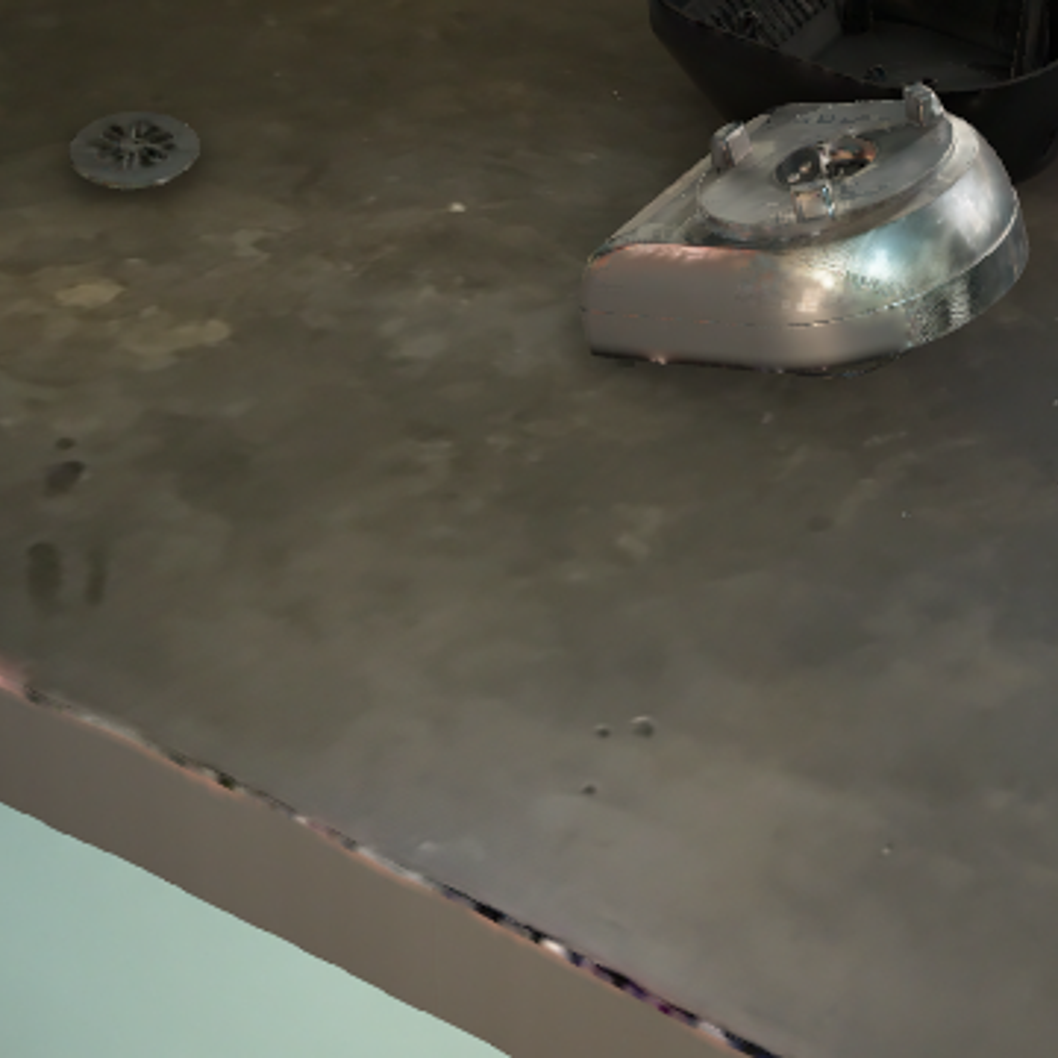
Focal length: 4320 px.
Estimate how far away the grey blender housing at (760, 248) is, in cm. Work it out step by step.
Real span ≈ 18.6 cm
Edges: (582, 274), (1020, 211)
Apparent span = √((1020 - 582)² + (274 - 211)²) = 443 px
Distance = focal length · real span / apparent span = 4320 · 18.6 / 443 = 181.4 cm
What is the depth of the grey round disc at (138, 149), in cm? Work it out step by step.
Real span ≈ 5.8 cm
Edges: (70, 149), (199, 149)
Apparent span = 199 - 70 = 129 px
Distance = focal length · real span / apparent span = 4320 · 5.8 / 129 = 194.2 cm
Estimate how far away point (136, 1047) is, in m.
2.02
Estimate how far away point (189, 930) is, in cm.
193.4
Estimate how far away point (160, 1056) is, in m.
2.01
